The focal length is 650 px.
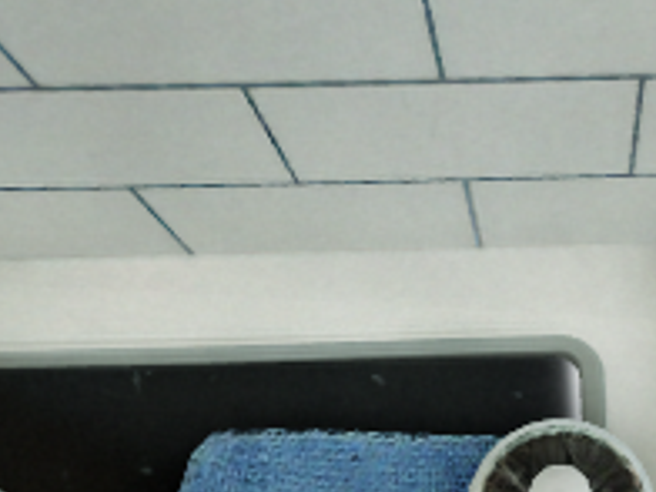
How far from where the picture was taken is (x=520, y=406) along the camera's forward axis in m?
0.181

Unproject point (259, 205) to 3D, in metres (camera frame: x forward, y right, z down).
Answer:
(0.226, -0.013, -0.011)

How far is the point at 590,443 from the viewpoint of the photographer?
0.141 metres

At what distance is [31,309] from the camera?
10.35 inches

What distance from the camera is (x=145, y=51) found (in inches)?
7.23

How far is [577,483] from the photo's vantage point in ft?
0.401

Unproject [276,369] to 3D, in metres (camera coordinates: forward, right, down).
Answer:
(0.215, -0.009, 0.039)

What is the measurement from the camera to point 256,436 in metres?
0.194

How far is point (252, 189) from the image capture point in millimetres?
220

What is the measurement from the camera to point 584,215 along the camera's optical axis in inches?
7.77

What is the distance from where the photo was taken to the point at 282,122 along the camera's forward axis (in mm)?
193
